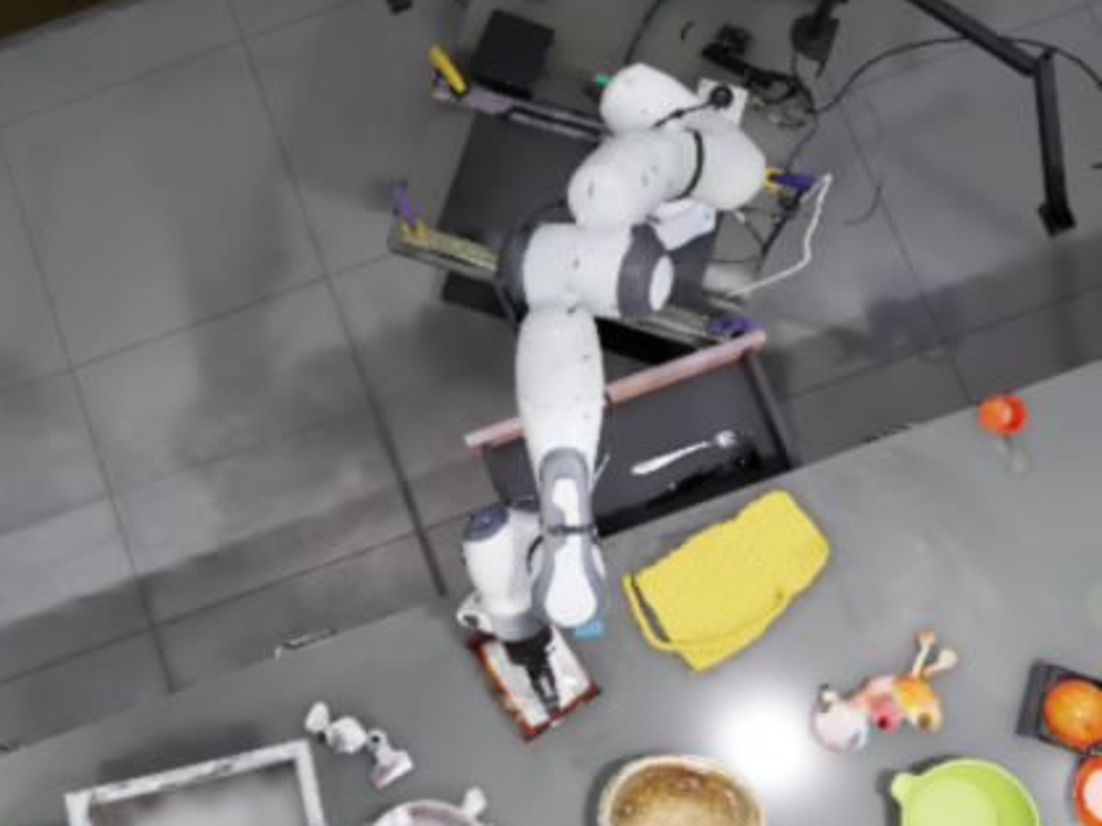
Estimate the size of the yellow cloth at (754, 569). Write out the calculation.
Actual size ≈ 30.4 cm
Edges: (644, 635), (818, 531)
Size in pixels = √((818 - 644)² + (635 - 531)²) = 203 px
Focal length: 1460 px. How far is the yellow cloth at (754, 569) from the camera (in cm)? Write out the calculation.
Distance = focal length × actual size / size in pixels = 1460 × 30.4 / 203 = 218.6 cm
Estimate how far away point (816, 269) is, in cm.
322.9
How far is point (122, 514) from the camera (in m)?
3.214
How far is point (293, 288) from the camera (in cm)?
328.6
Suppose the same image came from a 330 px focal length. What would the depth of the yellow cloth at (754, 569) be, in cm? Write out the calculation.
Distance = focal length × actual size / size in pixels = 330 × 30.4 / 203 = 49.4 cm
